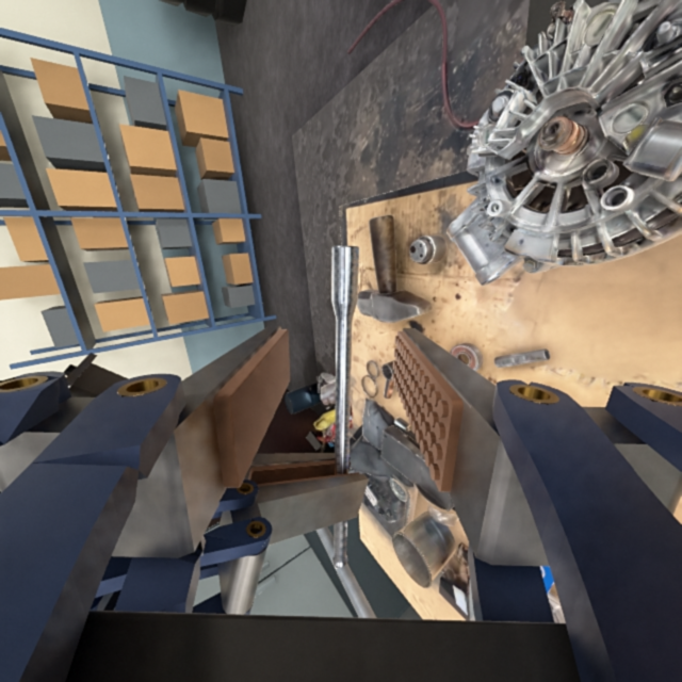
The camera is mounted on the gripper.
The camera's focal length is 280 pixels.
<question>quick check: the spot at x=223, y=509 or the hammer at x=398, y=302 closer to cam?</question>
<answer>spot at x=223, y=509</answer>
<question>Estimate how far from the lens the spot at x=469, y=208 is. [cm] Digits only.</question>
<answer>23.2</answer>
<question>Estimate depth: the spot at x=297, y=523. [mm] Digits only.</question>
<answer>118</answer>
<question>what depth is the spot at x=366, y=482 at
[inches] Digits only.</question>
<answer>5.4</answer>
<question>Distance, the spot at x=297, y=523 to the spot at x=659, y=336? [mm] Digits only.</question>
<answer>297</answer>
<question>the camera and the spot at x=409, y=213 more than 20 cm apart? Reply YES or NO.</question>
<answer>YES</answer>
